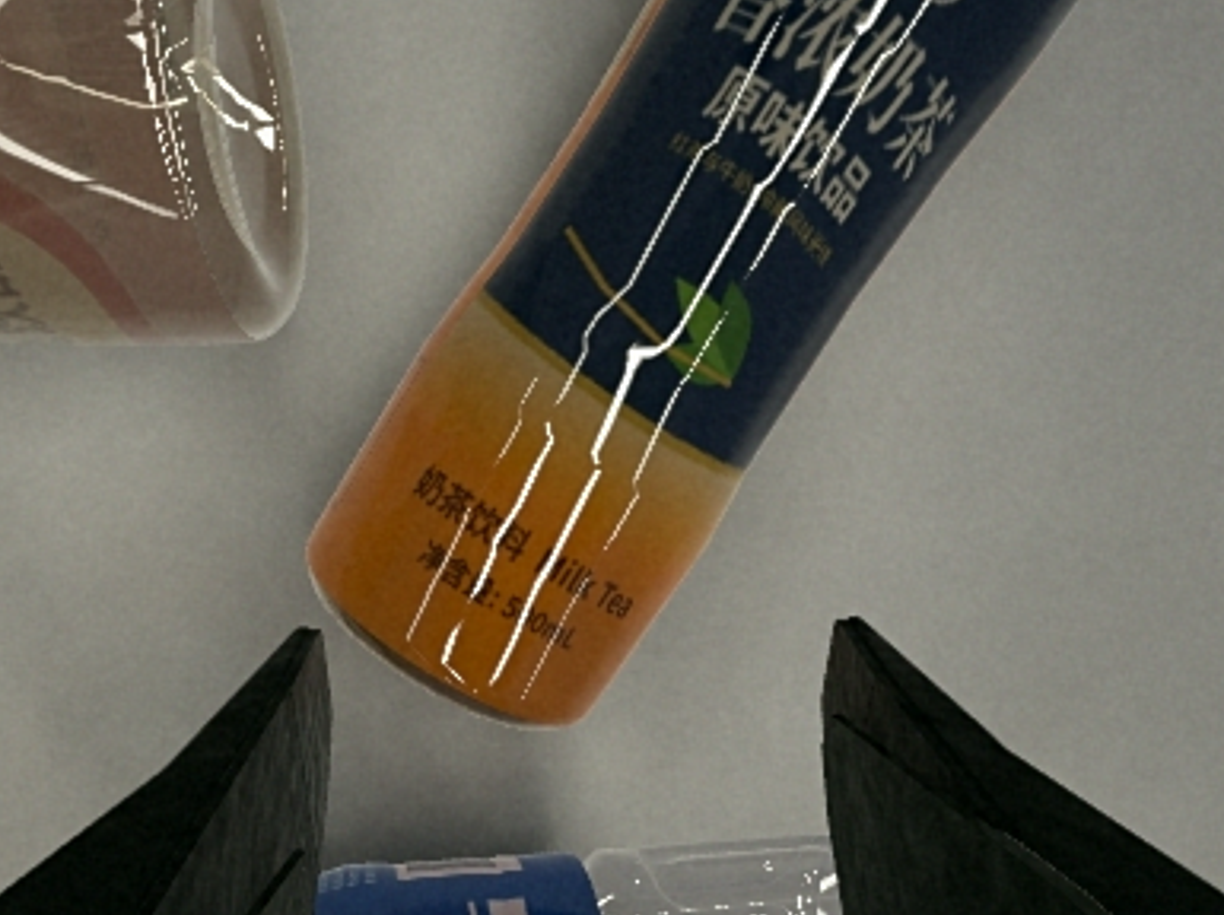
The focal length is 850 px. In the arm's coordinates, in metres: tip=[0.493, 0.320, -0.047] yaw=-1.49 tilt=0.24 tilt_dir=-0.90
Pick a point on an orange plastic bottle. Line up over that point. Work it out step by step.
Orange plastic bottle: at (882, 87)
Spot straight below the gripper: (528, 622)
Gap right in the image ≈ 0.054 m
Gap up in the image ≈ 0.079 m
Image right, in the arm's axes = (cos(yaw), sin(yaw)) = (cos(-1.49), sin(-1.49)) = (0.081, -0.997)
Image up, in the arm's axes = (-sin(yaw), cos(yaw)) = (0.997, 0.081)
Move = gap right × image right + gap up × image up = 0.054 × (0.081, -0.997) + 0.079 × (0.997, 0.081) = (0.083, -0.047) m
Target = tip + move = (0.493, 0.320) + (0.083, -0.047) = (0.576, 0.273) m
Length of the move = √(0.083² + (-0.047)²) = 0.095 m
Lined up before the move (within 0.02 m)? 0.095 ≥ 0.02, so no
